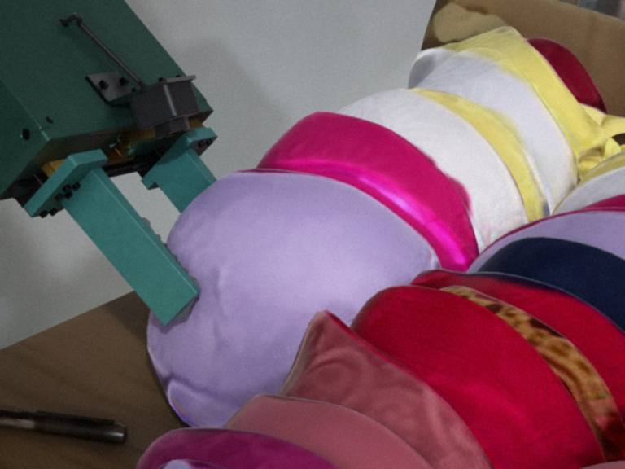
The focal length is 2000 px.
What distance is there between the surface at 430,181 and the surface at 579,8? Tell me briefly.
Answer: Around 20.8 centimeters.
Which object lies further away from the lens, the surface at 492,317 or the surface at 233,243? Tell me briefly.
Answer: The surface at 233,243, it's more distant.
What is the distance between the camera and the surface at 580,317? Tell me briefly.
Answer: Close to 85.0 centimeters.
The surface at 579,8 farther than the surface at 618,398 by? Tell me briefly.
Answer: Estimated 30.2 centimeters.
What distance is the dark pen @ 58,422 from the camera at? Tell me briefly.
Answer: Estimated at 92.8 centimeters.
How much distance separates the camera from the surface at 430,181? Tell me briefly.
Answer: Depth: 98.9 centimeters.
Find the distance between the surface at 564,85 and the camera. Tell me briefly.
Answer: 107.4 centimeters.
